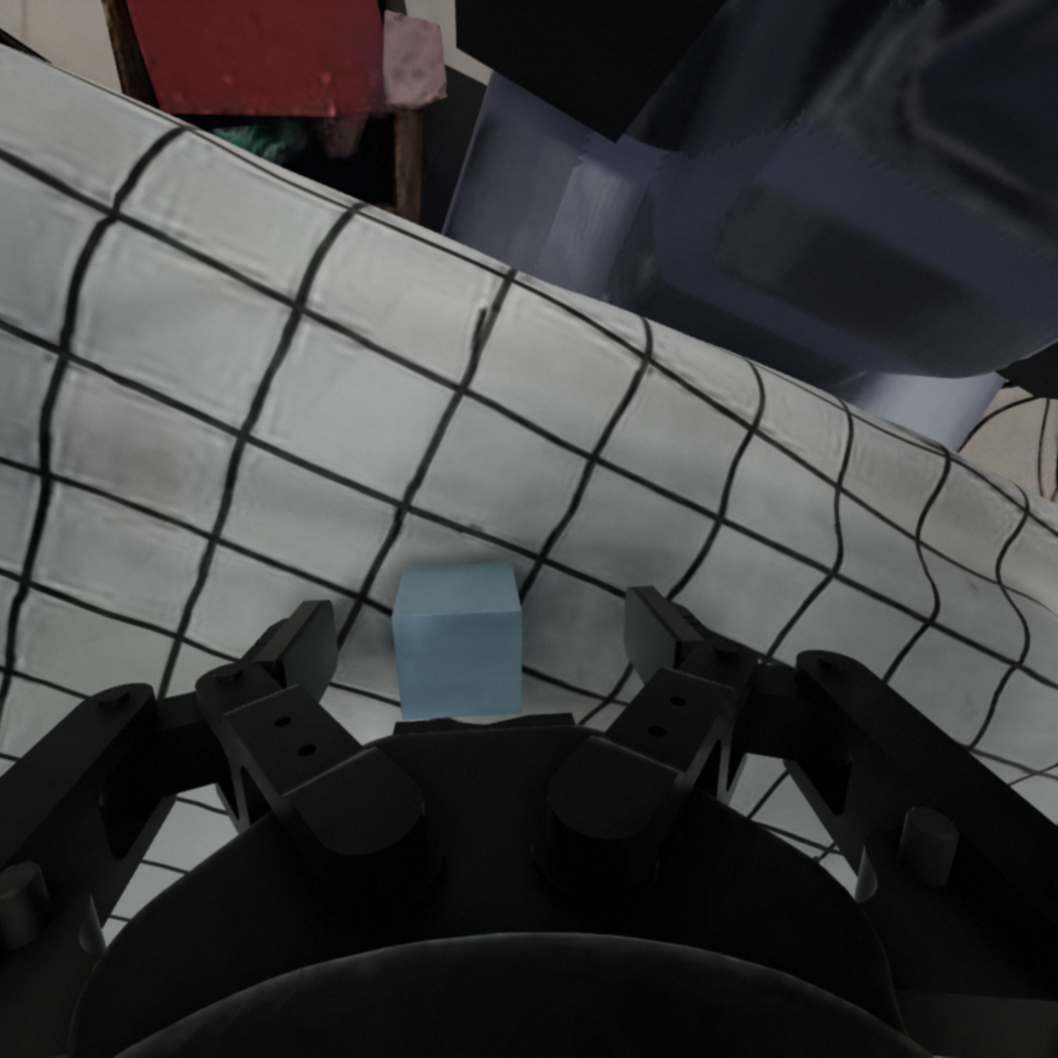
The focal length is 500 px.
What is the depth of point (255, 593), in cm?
16.1
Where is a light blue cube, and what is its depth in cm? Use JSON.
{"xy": [482, 606], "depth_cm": 13.6}
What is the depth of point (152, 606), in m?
0.161
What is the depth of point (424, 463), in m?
0.146
